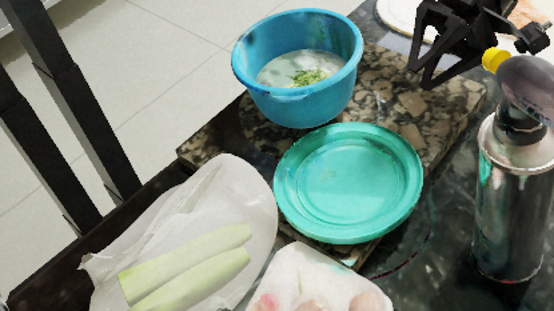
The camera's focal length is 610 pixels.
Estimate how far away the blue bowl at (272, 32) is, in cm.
76.2
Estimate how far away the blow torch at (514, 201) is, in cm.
53.1
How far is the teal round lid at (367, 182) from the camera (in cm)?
70.4
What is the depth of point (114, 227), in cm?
74.9
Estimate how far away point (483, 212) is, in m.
0.576
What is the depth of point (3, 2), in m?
0.893
